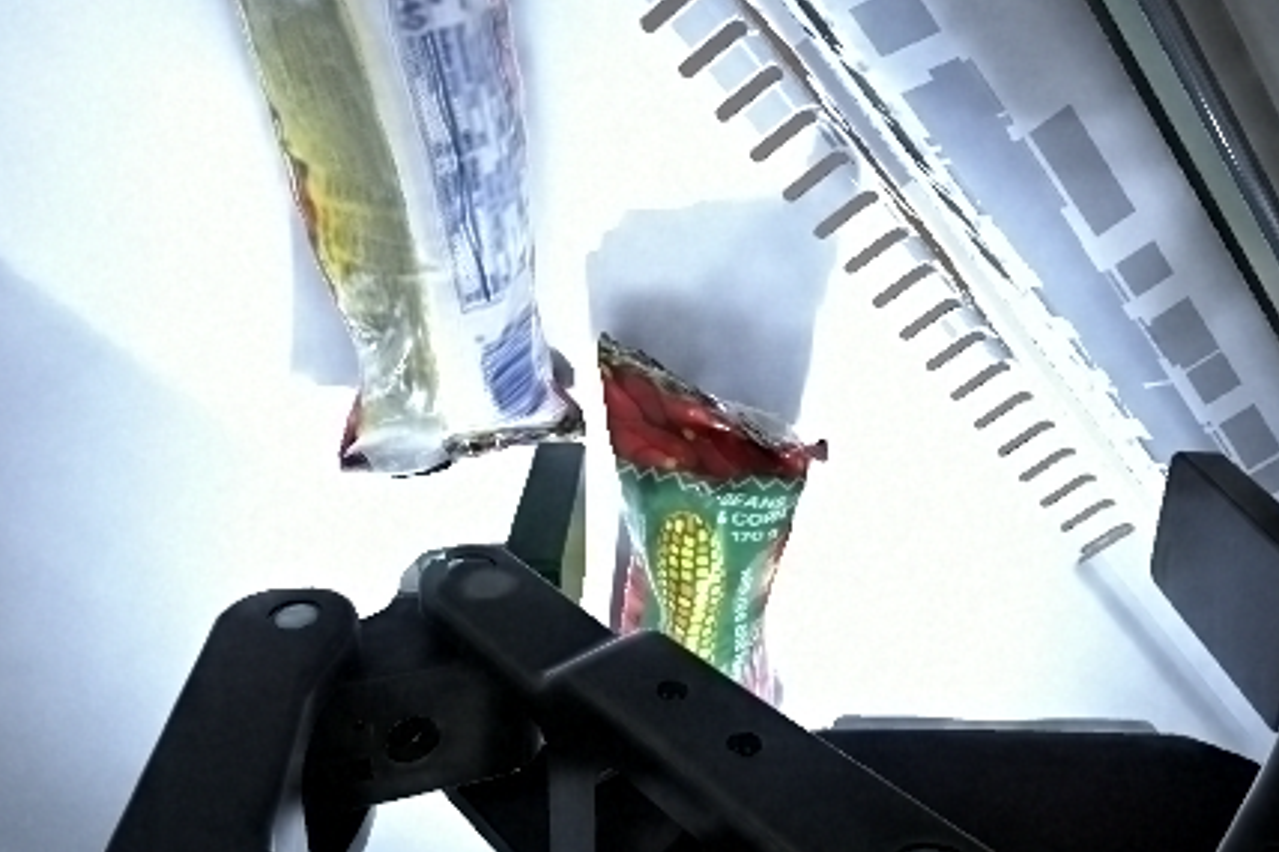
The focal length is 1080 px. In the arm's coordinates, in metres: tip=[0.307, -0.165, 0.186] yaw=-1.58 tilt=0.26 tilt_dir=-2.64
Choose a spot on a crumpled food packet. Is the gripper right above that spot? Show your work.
Crumpled food packet: at (401, 118)
Spot straight below the gripper: (712, 139)
Error right in the picture ~ -0.078 m
Error up in the picture ~ 0.022 m
Picture right, in the arm's axes = (cos(yaw), sin(yaw)) = (cos(-1.58), sin(-1.58)) = (-0.009, -1.000)
Picture up, in the arm's axes = (-sin(yaw), cos(yaw)) = (1.000, -0.009)
Move = error right * picture right + error up * picture up = -0.078 * (-0.009, -1.000) + 0.022 * (1.000, -0.009) = (0.023, 0.078) m
Target = tip + move = (0.307, -0.165) + (0.023, 0.078) = (0.330, -0.087) m
Length of the move = sqrt(0.023**2 + 0.078**2) = 0.081 m
Lined up (within 0.02 m)? 0.081 >= 0.02, so no
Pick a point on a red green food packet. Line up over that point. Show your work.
Red green food packet: at (688, 446)
Spot straight below the gripper: (712, 139)
Error right in the picture ~ -0.010 m
Error up in the picture ~ -0.075 m
Picture right, in the arm's axes = (cos(yaw), sin(yaw)) = (cos(-1.58), sin(-1.58)) = (-0.009, -1.000)
Picture up, in the arm's axes = (-sin(yaw), cos(yaw)) = (1.000, -0.009)
Move = error right * picture right + error up * picture up = -0.010 * (-0.009, -1.000) + (-0.075) * (1.000, -0.009) = (-0.075, 0.011) m
Target = tip + move = (0.307, -0.165) + (-0.075, 0.011) = (0.232, -0.154) m
Length of the move = sqrt((-0.075)**2 + 0.011**2) = 0.076 m
Lined up to begin with (within 0.02 m)? 0.076 >= 0.02, so no
